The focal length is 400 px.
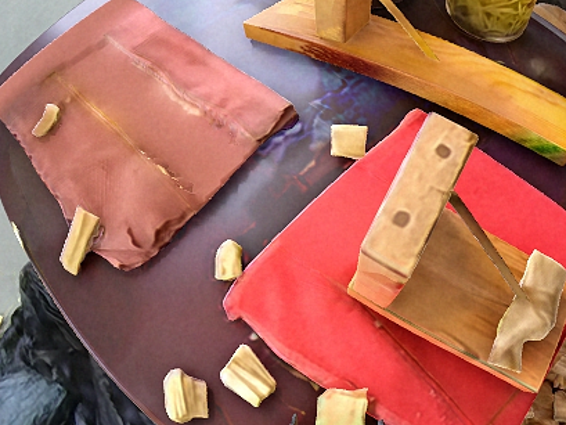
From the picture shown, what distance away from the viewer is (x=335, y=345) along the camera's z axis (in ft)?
0.590

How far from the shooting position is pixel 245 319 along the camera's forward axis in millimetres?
194

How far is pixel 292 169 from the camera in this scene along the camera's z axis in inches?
8.98

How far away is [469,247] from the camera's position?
0.175 meters

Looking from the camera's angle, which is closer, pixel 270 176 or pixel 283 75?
pixel 270 176

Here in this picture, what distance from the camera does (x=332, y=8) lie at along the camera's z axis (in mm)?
221

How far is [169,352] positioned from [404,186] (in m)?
0.148

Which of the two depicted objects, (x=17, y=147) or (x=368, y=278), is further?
(x=17, y=147)

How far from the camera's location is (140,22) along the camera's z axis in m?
0.296

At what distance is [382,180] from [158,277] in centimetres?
13.4

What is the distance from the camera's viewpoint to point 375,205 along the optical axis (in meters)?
0.207

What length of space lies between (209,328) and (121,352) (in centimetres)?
5.4

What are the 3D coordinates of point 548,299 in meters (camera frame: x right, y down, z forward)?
(0.117, 0.037, 0.147)

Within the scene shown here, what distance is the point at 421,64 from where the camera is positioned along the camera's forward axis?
0.748ft

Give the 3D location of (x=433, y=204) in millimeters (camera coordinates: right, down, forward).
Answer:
(47, -3, 120)

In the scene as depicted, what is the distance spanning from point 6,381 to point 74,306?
389 mm

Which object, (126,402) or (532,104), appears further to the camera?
(126,402)

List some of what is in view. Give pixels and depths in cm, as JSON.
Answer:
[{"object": "small wooden stand", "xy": [408, 252], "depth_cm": 11.5}, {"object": "long wooden plank", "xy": [338, 13], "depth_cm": 22.1}, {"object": "pink cloth", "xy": [163, 115], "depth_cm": 25.1}, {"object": "crumpled beige strip", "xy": [527, 324], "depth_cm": 14.3}]
